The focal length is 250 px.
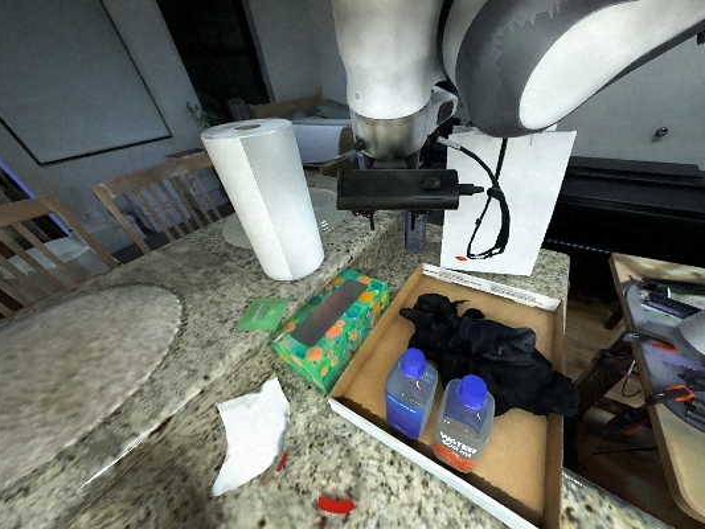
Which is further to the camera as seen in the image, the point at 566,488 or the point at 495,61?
the point at 566,488

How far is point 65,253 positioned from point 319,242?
1.238 m

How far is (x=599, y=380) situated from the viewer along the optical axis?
827mm

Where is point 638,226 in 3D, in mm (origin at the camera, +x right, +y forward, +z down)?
(1346, 1039, -176)

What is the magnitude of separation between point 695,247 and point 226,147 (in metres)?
2.200

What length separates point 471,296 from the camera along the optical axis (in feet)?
1.913

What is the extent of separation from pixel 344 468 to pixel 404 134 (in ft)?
1.495

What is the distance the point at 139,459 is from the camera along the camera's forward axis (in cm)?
36.4

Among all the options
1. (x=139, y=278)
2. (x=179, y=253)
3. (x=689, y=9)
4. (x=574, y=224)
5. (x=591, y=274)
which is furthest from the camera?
(x=591, y=274)

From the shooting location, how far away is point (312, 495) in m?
0.357

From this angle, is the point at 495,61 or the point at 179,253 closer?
the point at 495,61

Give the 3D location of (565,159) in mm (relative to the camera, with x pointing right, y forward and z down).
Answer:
(421, 450, -206)

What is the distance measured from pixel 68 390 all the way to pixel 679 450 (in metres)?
0.974

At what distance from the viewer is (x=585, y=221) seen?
1430 millimetres

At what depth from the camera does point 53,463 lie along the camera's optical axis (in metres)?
0.341

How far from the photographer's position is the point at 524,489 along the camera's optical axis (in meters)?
0.310

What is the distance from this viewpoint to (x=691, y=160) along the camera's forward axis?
1.080 meters
